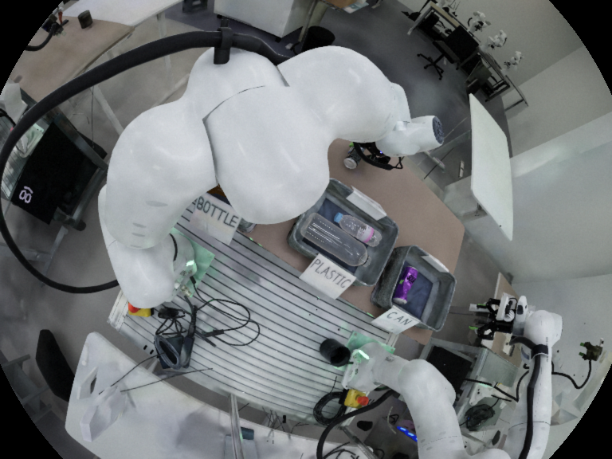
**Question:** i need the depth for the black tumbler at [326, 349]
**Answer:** 728 mm.

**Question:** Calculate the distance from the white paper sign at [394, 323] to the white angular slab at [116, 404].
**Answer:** 863 mm.

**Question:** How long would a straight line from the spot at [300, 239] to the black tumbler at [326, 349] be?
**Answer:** 403 mm.

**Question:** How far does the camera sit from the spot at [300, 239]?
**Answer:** 672 mm.

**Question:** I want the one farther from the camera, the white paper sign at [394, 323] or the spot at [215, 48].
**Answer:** The white paper sign at [394, 323].

